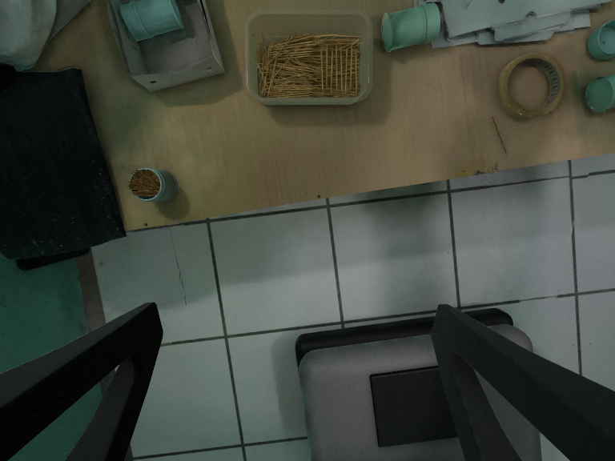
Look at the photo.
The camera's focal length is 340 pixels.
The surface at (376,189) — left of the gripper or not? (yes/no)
No

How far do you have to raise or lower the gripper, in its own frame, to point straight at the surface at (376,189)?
Down 11.9 cm

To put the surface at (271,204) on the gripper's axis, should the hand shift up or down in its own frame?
Down

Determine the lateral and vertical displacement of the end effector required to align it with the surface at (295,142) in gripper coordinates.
Left 1.3 cm, then down 5.3 cm

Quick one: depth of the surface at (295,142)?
52.8 cm

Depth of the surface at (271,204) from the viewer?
53.6 cm

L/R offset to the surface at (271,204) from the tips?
Left 5.0 cm

